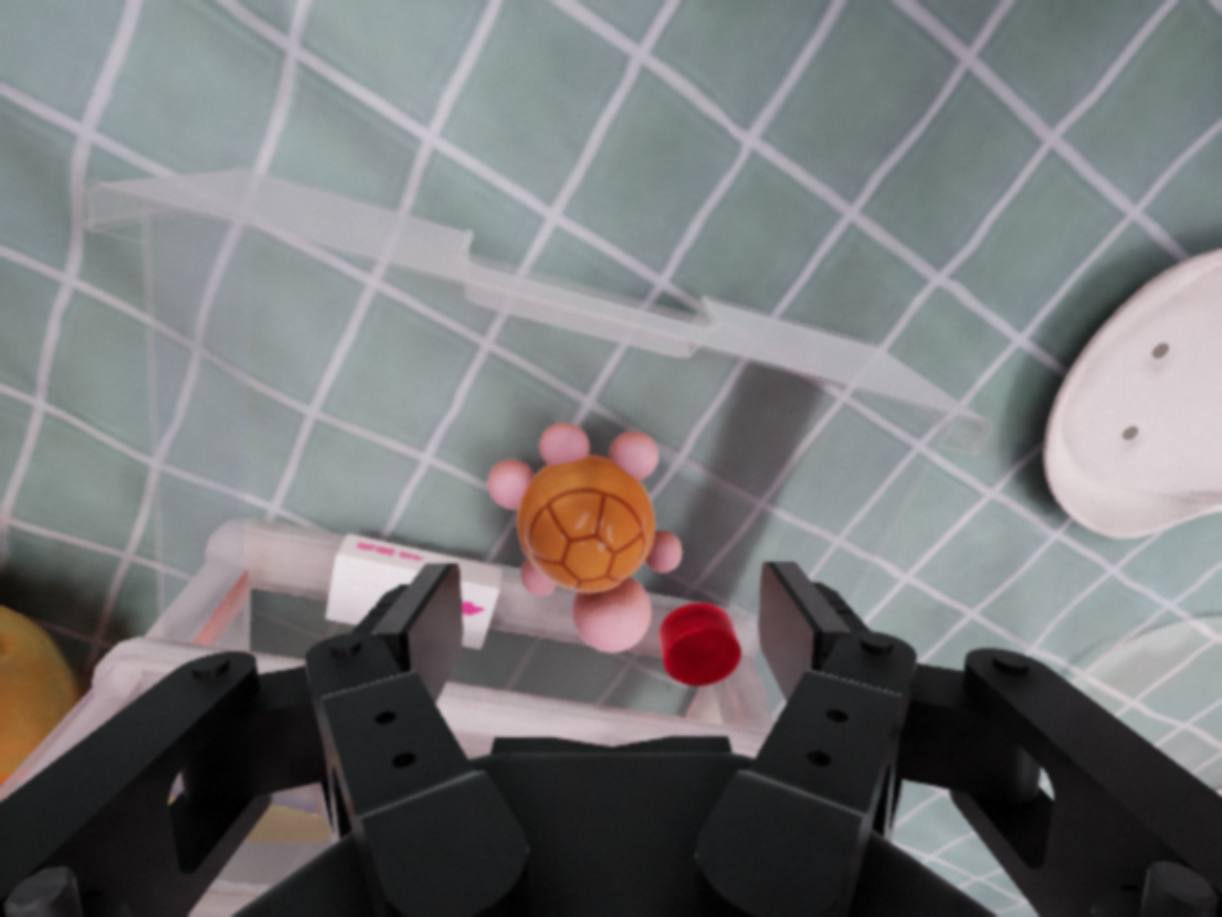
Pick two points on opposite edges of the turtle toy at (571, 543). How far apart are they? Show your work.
True size ≈ 4.7 cm
Edge pixels: (525, 560), (654, 513)
Size in the image = sqrt((654 - 525)^2 + (560 - 513)^2) = 137 px
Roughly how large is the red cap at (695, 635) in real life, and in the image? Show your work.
True size ≈ 3.4 cm
Edge pixels: (685, 605), (711, 683)
Size in the image = sqrt((711 - 685)^2 + (683 - 605)^2) = 82 px
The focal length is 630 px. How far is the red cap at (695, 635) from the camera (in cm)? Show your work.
Distance = focal length * true size / size in the image = 630 * 3.4 / 82 = 26.1 cm
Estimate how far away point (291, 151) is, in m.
0.177
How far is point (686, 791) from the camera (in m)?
0.073
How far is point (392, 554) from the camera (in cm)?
22.2
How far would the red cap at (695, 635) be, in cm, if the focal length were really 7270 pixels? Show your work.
Distance = focal length * true size / size in the image = 7270 * 3.4 / 82 = 301.4 cm
